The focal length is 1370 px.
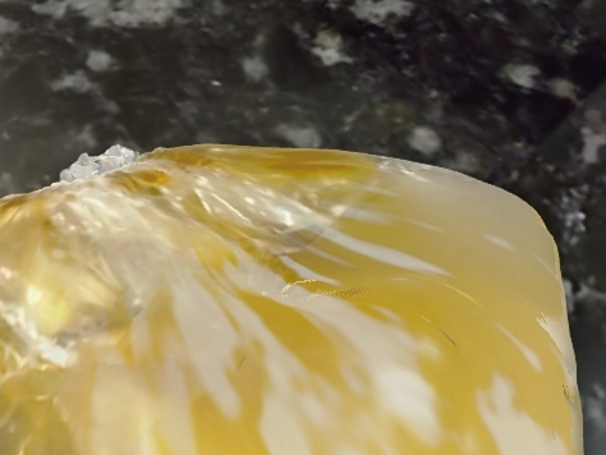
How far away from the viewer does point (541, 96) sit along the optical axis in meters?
0.389

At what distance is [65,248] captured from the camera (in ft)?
0.959

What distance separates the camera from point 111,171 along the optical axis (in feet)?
1.059

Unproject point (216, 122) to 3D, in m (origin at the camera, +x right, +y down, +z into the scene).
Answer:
(-0.024, -0.029, 0.375)

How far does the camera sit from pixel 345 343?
0.903 ft

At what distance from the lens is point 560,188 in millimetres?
372

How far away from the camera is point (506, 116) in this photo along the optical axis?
1.259 ft

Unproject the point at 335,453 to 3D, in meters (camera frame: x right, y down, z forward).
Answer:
(0.006, 0.043, 0.259)

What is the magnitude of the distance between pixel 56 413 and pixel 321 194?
0.095 metres

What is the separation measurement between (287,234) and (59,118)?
8.8 cm

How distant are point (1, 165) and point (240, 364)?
0.124 metres

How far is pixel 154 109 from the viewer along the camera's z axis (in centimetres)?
37.6

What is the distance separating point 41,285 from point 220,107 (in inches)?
4.19

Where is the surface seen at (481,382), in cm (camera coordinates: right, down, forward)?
(3.6, 3.2, 27.8)

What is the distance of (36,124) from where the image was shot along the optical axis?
1.214ft

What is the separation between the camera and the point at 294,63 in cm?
38.8
